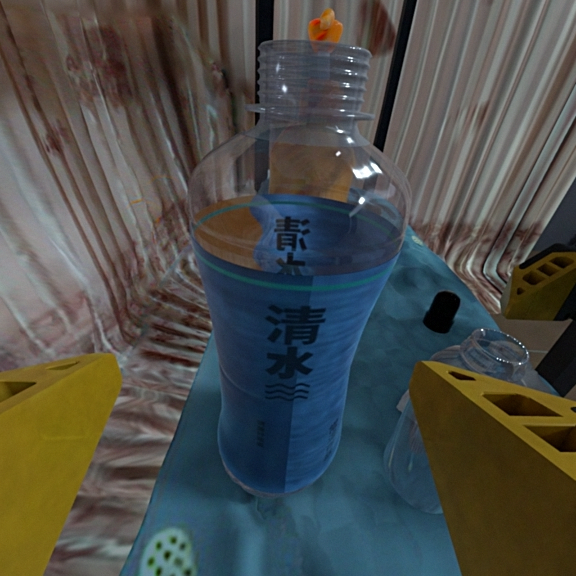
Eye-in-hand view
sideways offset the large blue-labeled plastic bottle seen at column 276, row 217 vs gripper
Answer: 0.004 m to the right
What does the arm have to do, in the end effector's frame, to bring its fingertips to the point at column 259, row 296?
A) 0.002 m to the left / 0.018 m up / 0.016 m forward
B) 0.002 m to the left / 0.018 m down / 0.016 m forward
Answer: A
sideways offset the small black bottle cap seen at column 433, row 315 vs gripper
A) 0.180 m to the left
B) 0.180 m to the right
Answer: B
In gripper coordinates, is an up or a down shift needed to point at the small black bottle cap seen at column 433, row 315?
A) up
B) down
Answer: B
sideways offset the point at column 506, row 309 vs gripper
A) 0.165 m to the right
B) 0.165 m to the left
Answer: A
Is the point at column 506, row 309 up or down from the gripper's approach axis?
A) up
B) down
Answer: B
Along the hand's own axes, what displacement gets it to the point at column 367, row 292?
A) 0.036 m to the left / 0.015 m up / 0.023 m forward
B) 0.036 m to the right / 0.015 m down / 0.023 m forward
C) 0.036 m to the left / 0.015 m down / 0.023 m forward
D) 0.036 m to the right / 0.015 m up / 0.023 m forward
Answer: D
